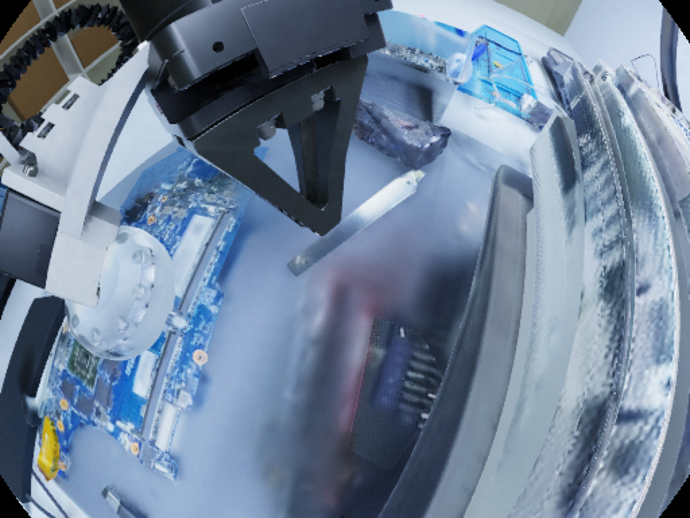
Prompt: Does point (165, 289) or the silver metal strip seen at (404, 185) sit farther from the camera?
Response: The silver metal strip seen at (404, 185).

Prompt: Checking: how far is the blue motherboard seen at (201, 244) from my camera right now (centimeters)?
Response: 15 cm.

Prompt: please estimate depth for point (445, 29)
Give it in centimeters.
Response: 23 cm.

Prompt: How far from point (214, 161) is the blue motherboard seen at (201, 244) (centimeters)?
Response: 10 cm.

Prompt: If you measured straight from point (95, 215) to point (165, 289) with a ruler, what would you get (centimeters)?
Response: 7 cm.

